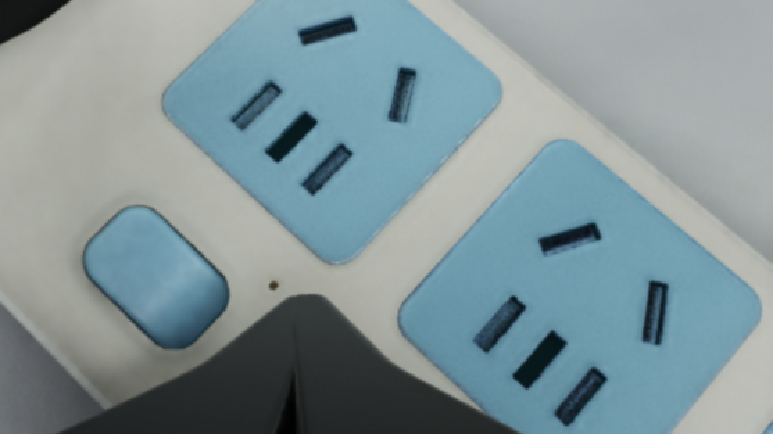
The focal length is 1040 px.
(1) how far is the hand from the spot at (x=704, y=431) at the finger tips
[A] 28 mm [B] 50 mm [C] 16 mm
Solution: B
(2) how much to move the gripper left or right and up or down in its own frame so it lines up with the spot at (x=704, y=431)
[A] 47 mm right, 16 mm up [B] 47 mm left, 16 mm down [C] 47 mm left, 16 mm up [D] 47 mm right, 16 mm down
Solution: D
